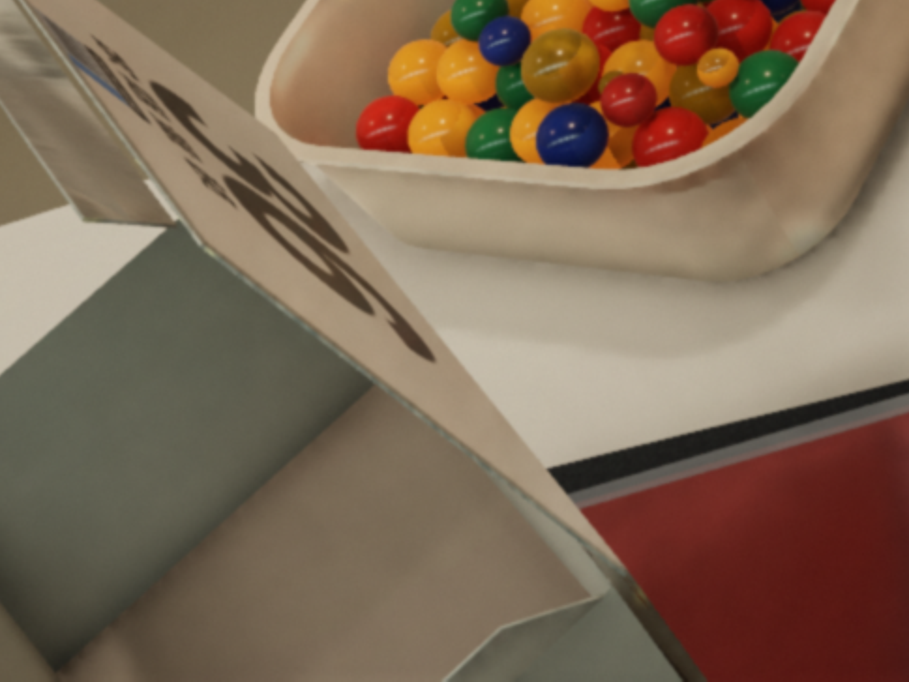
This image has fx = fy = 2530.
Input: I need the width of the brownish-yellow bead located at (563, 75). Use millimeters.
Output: That'd be about 19 mm.
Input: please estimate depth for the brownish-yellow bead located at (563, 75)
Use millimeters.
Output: 612 mm, roughly.
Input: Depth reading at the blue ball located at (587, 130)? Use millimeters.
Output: The blue ball located at (587, 130) sits about 593 mm away.
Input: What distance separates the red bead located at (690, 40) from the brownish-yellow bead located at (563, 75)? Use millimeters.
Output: Roughly 33 mm in a straight line.
